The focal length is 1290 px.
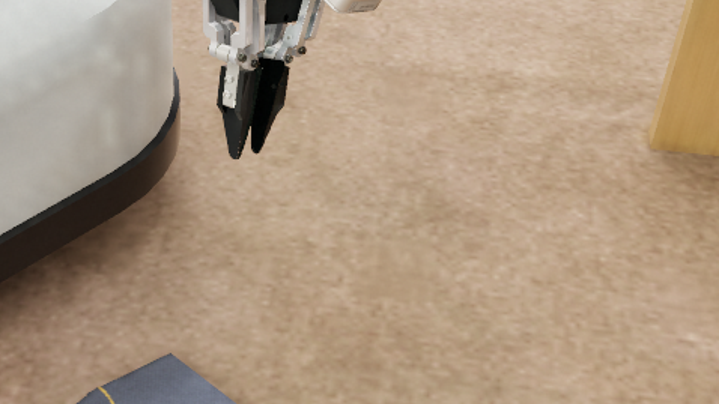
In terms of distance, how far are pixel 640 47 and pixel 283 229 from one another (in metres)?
0.49

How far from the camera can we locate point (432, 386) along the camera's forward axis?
1053mm

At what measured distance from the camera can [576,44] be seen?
144.0cm

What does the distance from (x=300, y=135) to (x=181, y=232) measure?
0.598ft

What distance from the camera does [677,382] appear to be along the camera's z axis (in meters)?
1.08

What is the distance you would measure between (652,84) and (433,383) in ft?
1.61

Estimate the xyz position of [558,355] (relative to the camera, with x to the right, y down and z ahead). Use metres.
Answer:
(0.165, 0.128, 1.089)

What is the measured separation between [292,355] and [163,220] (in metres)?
0.20

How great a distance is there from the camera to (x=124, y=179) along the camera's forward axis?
107.1 cm

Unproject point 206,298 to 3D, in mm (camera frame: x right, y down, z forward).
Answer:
(-132, 83, 1111)

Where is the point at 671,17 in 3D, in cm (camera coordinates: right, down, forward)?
(34.2, -20.3, 149.0)

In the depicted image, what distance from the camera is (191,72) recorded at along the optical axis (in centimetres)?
136.1

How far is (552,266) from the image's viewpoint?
3.841 feet

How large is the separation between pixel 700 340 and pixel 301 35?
0.49 meters

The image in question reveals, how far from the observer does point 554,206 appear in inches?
48.55

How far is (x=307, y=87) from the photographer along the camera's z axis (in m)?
1.35

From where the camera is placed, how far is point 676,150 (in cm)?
130.7
